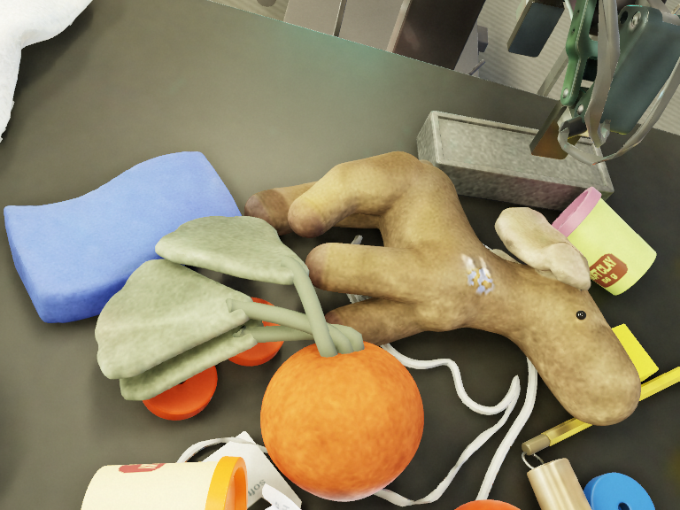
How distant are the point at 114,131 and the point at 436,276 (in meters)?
0.218

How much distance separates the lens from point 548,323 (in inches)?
13.25

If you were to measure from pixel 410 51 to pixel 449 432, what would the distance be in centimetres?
56.2

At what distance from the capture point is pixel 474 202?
1.431 ft

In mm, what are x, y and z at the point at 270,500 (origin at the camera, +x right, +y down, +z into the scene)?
(-27, 97, 257)

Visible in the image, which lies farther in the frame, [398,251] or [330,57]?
[330,57]

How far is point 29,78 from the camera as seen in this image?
1.339 feet

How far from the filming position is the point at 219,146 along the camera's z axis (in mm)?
412

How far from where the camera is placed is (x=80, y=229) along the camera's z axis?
332mm

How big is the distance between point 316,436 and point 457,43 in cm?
62.5

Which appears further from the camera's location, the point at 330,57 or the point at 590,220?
the point at 330,57

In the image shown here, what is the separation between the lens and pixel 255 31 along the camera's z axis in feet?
1.594

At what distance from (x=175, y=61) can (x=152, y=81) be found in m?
0.027

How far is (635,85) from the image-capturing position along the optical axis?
298 millimetres

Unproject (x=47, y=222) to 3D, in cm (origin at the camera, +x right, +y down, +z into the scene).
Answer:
(-14.9, -1.6, 33.2)

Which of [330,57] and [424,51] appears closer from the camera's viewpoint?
[330,57]

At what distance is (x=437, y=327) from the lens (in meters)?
0.343
